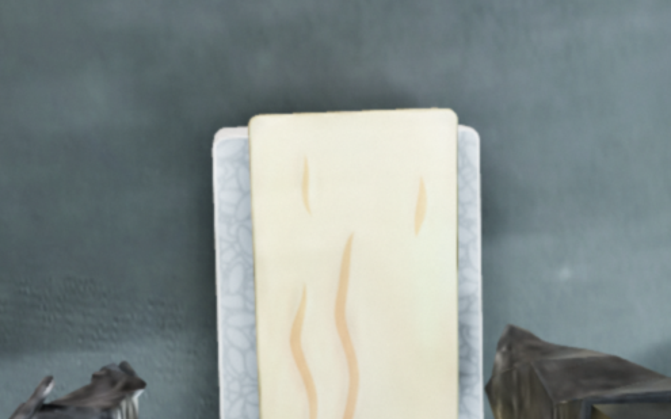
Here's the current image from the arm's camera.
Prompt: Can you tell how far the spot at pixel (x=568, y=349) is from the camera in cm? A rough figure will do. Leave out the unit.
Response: 14

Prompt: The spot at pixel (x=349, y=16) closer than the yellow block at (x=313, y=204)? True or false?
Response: false

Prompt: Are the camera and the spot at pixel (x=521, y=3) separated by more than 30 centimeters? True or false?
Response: false

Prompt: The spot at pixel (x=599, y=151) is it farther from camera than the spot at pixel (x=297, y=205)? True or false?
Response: true

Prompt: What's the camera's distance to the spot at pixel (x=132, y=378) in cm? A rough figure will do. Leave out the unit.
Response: 14

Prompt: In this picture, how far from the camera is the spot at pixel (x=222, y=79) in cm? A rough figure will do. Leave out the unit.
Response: 18

